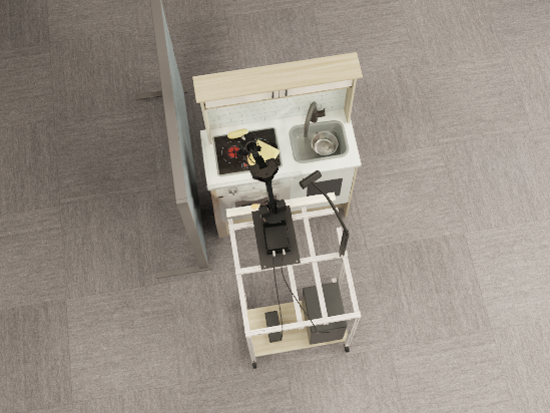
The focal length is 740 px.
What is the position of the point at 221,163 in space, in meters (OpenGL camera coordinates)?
(-0.227, 0.182, -3.170)

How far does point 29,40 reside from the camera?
418.4 centimetres

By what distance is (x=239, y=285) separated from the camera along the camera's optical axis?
117.97 inches

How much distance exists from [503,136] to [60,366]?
2524mm

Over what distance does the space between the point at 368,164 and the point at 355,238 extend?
1.358 ft

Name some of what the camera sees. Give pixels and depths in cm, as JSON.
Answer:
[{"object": "round metallic container", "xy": [326, 147], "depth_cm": 326.5}]

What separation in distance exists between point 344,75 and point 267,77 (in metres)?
0.29

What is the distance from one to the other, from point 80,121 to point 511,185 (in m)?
2.30

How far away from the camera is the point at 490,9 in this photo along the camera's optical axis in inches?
166.30

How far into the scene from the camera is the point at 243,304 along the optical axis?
9.733ft

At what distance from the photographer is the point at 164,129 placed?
3.96 meters

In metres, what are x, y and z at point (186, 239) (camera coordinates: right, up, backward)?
(-0.443, -0.164, -3.728)

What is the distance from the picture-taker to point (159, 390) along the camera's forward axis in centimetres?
345.1

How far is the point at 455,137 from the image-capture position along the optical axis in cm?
392.0

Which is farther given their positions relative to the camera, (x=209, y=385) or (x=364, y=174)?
(x=364, y=174)

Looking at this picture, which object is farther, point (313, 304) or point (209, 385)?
point (209, 385)

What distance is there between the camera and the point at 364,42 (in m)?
4.15

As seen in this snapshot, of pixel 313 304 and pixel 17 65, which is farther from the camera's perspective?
pixel 17 65
